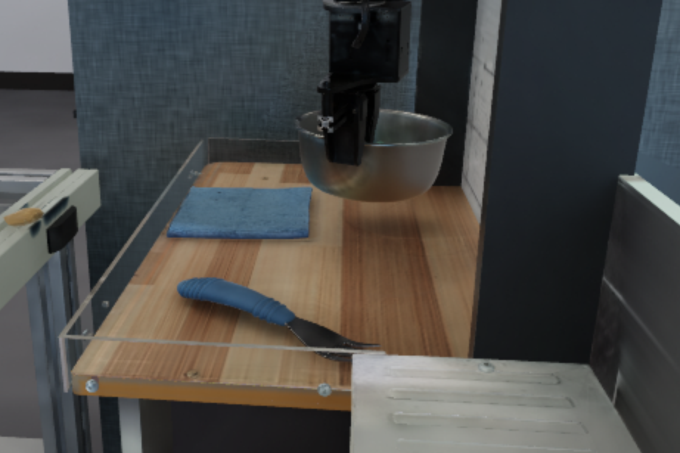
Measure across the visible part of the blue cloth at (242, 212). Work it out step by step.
Real span ≈ 10.7 cm
Edges: (177, 212), (309, 213)
Span in the image = √((309 − 177)² + (213 − 212)²) = 132 px
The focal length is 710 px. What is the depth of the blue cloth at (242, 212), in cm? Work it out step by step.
Distance = focal length × real span ÷ span in the image = 710 × 10.7 ÷ 132 = 57.6 cm
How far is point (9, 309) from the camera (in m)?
1.528
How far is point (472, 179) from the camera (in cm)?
60.8
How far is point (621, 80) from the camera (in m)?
0.297
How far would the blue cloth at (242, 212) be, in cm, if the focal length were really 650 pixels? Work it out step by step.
Distance = focal length × real span ÷ span in the image = 650 × 10.7 ÷ 132 = 52.7 cm
